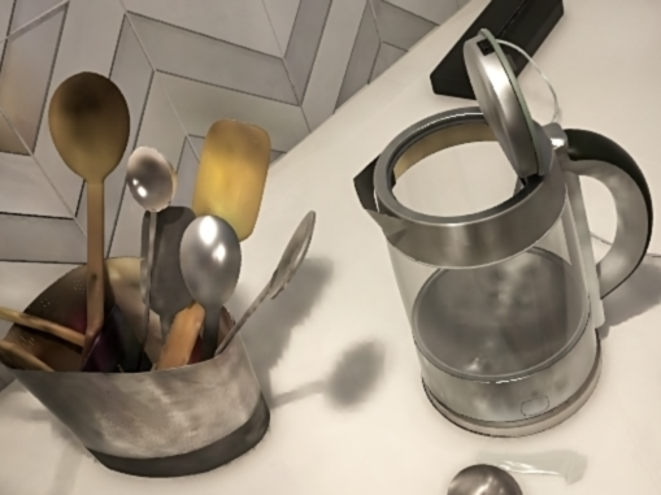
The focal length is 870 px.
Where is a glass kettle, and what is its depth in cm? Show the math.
Location: (509, 291)
Edges: (414, 338), (594, 132)
Size in the image = sqrt((594 - 414)**2 + (338 - 132)**2) = 274 px
Real size ~ 20.5 cm
Distance = focal length * real size / size in the image = 870 * 20.5 / 274 = 65.1 cm
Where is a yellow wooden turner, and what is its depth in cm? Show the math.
Location: (224, 194)
Edges: (222, 218), (243, 122)
Size in the image = sqrt((243 - 222)**2 + (218 - 122)**2) = 98 px
Real size ~ 7.8 cm
Distance = focal length * real size / size in the image = 870 * 7.8 / 98 = 69.2 cm
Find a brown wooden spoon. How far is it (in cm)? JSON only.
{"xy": [103, 134], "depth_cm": 67.7}
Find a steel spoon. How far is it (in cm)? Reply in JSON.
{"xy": [208, 269], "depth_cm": 68.1}
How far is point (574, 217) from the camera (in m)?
0.643
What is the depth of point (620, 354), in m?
0.745
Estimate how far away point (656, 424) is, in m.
0.691
